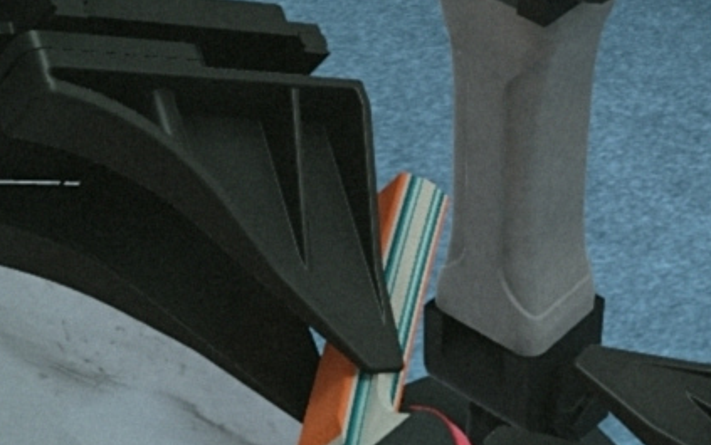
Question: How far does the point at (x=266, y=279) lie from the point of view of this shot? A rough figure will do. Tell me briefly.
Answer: The distance from the camera to the point at (x=266, y=279) is 18 in.

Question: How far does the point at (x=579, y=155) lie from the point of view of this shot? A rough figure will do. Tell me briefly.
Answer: The distance from the camera to the point at (x=579, y=155) is 32 in.

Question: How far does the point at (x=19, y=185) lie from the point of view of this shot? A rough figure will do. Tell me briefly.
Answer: The distance from the camera to the point at (x=19, y=185) is 19 in.

